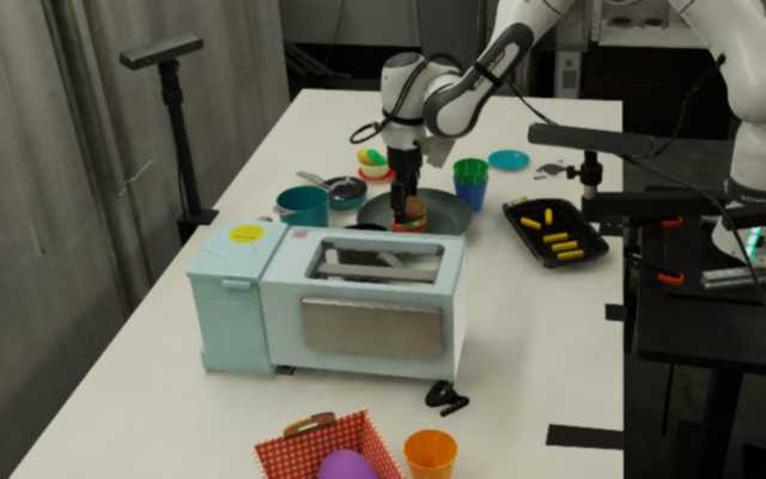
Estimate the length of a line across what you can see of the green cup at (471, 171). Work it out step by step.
Actual span: about 7.5 cm
Edge pixels: (453, 171), (488, 171)
Span in pixels = 488 - 453 = 35 px
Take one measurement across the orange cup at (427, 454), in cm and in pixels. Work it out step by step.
Actual span: about 7.8 cm
Edge pixels: (403, 454), (456, 454)
Span in pixels = 456 - 403 = 53 px
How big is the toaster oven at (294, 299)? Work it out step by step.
Actual span: about 46.0 cm
Edge pixels: (191, 290), (467, 314)
Span in pixels = sqrt((467 - 191)^2 + (314 - 290)^2) = 277 px
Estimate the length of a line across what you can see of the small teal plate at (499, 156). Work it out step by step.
Actual span: about 9.8 cm
Edge pixels: (488, 159), (528, 159)
Span in pixels = 528 - 488 = 40 px
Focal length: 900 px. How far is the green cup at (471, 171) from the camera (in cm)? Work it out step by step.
Depth = focal length * actual span / span in pixels = 900 * 7.5 / 35 = 192.9 cm
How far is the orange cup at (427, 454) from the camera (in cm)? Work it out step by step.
Depth = focal length * actual span / span in pixels = 900 * 7.8 / 53 = 132.5 cm
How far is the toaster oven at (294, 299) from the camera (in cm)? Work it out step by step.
Depth = focal length * actual span / span in pixels = 900 * 46.0 / 277 = 149.5 cm
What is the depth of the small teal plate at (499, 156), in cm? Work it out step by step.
Depth = focal length * actual span / span in pixels = 900 * 9.8 / 40 = 220.5 cm
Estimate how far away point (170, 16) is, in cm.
265.6
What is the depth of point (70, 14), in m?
2.220
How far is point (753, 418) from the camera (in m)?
2.438
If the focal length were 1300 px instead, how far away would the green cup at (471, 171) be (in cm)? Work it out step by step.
Depth = focal length * actual span / span in pixels = 1300 * 7.5 / 35 = 278.6 cm
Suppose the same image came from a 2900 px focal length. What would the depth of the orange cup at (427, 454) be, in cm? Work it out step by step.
Depth = focal length * actual span / span in pixels = 2900 * 7.8 / 53 = 426.8 cm
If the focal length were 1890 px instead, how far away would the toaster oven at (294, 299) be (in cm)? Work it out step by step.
Depth = focal length * actual span / span in pixels = 1890 * 46.0 / 277 = 313.9 cm
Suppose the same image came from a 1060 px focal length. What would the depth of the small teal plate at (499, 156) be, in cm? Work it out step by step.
Depth = focal length * actual span / span in pixels = 1060 * 9.8 / 40 = 259.7 cm
